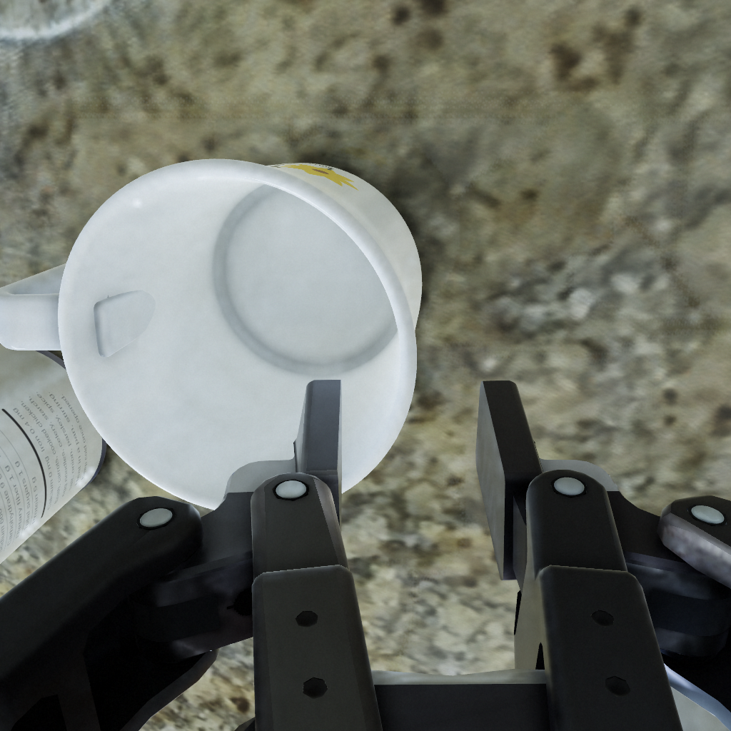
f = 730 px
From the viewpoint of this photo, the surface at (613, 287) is 10 inches away.
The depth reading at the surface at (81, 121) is 10 inches.
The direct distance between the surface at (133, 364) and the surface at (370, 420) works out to 3 inches.
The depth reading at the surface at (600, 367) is 10 inches.
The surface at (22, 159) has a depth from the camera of 11 inches.
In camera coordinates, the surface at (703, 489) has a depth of 11 inches.
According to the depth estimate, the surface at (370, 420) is 8 inches from the camera.
